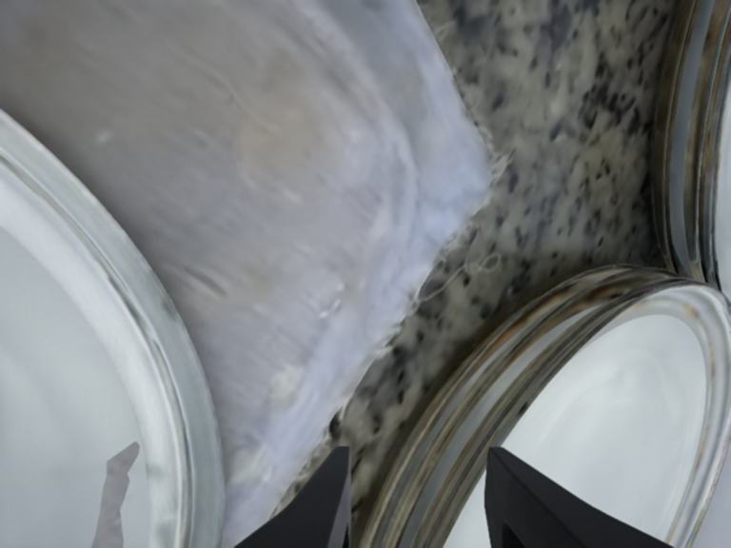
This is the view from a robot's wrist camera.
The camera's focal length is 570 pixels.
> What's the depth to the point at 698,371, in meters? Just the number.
0.402
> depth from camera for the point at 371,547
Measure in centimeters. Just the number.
28.8
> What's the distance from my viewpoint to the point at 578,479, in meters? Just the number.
0.333
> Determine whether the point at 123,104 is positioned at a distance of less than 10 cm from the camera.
No.
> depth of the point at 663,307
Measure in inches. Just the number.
13.3
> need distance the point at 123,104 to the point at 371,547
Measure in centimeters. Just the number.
23.4
